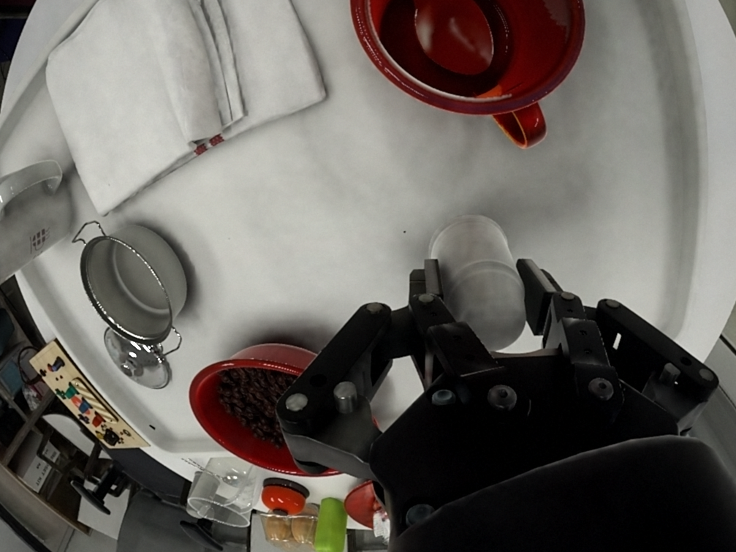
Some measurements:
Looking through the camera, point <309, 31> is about 17 cm away.
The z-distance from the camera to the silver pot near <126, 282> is 26 cm.
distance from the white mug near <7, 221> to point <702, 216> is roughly 53 cm
